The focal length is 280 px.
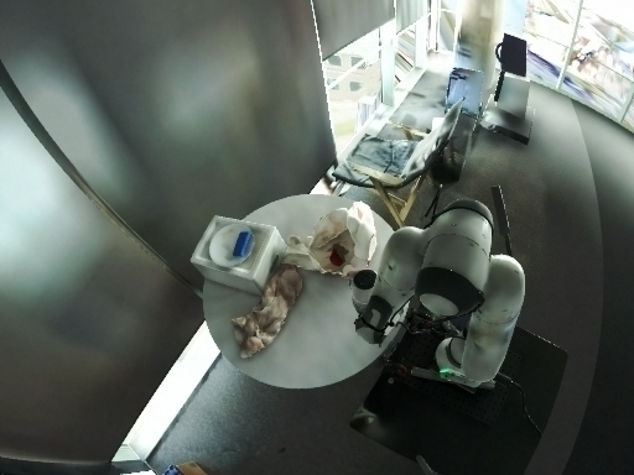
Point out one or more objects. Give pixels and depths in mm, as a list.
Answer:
- brown cloth [271, 308]: 1146 mm
- white box [265, 254]: 1185 mm
- white plate [218, 254]: 1212 mm

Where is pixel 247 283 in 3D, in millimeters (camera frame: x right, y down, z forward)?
(-306, 203, 1176)

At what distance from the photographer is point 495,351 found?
489 mm

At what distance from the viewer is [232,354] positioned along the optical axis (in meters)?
1.098

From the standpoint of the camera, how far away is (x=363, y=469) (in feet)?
4.176

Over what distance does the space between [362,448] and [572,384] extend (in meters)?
1.623

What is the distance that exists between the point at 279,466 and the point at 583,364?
233.7 cm

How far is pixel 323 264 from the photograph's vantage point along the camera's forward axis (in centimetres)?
128.2

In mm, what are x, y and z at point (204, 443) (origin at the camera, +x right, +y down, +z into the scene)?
(-785, 1444, 1459)

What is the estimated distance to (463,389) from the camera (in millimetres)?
818

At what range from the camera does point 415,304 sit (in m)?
1.830

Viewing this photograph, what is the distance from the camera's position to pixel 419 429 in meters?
0.779

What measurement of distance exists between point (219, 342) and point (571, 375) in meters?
2.384

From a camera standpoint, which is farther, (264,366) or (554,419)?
(554,419)

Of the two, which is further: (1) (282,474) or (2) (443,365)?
(1) (282,474)

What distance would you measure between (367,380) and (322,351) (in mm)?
769

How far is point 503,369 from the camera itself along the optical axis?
0.819 meters

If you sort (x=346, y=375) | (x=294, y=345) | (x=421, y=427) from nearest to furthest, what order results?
(x=421, y=427)
(x=346, y=375)
(x=294, y=345)
